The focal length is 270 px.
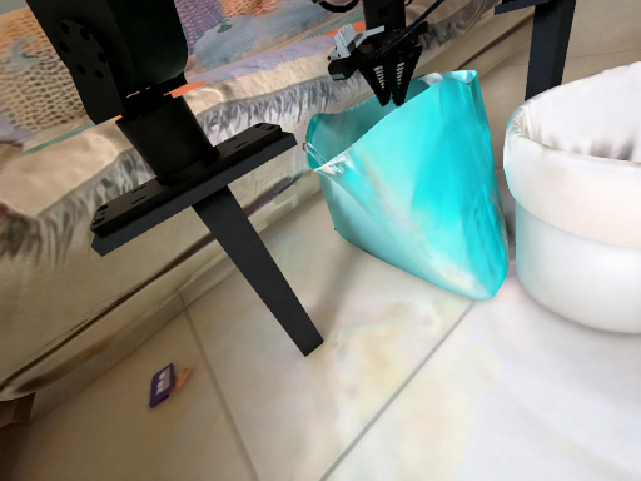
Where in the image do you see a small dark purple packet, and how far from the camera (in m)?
(168,382), 0.514 m

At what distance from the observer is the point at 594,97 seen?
1.170ft

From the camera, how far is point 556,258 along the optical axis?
325 millimetres

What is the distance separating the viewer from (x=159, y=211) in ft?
0.810

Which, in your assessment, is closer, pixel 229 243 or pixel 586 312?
pixel 229 243

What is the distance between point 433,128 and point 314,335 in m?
0.357

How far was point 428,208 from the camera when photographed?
1.238 feet

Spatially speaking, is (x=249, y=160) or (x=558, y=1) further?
(x=558, y=1)

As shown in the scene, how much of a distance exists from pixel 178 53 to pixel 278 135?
10.4cm

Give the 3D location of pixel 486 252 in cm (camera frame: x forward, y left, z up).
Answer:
(42.9, -26.2, -1.9)

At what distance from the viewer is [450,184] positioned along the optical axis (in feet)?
1.236

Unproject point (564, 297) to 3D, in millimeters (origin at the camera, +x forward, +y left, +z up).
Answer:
(353, -316, -74)

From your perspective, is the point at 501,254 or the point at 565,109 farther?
the point at 501,254

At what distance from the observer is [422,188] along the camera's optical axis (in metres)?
0.367

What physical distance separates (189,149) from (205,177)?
27 millimetres

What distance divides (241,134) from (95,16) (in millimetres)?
152

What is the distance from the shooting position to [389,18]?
37.1 centimetres

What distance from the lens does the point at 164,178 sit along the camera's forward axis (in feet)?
0.828
